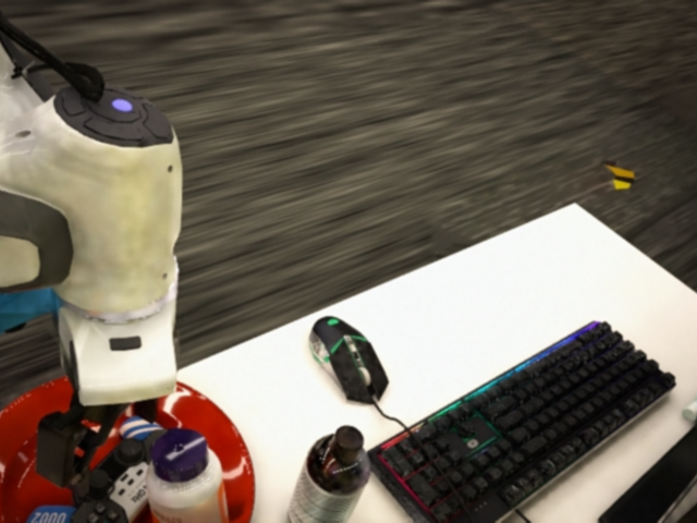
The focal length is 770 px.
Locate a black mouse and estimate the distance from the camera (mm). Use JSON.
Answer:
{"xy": [342, 355], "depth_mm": 876}

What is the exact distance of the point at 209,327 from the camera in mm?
1886

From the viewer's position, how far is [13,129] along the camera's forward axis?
0.45m

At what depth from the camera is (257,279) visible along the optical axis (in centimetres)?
205.9

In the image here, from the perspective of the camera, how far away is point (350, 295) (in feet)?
6.90

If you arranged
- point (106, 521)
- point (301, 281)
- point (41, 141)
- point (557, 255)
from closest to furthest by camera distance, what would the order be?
point (41, 141) < point (106, 521) < point (557, 255) < point (301, 281)

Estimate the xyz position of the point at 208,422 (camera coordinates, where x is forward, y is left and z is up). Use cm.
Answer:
(77.4, 14.1, -16.2)

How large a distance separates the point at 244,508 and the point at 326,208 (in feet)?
5.62

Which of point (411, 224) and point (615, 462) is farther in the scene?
point (411, 224)

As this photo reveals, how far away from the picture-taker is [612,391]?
0.94 metres

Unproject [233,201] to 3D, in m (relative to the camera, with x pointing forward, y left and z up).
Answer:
(2.288, 0.343, 0.180)

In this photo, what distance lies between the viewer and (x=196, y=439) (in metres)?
0.64

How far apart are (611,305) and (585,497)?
36.0cm

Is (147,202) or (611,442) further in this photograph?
(611,442)

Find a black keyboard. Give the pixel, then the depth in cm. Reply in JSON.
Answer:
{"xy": [501, 471], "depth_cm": 81.2}

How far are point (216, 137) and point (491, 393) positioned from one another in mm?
1821

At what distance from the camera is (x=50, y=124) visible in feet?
1.43

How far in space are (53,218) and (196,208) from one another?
1.79 m

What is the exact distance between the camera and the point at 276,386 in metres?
0.85
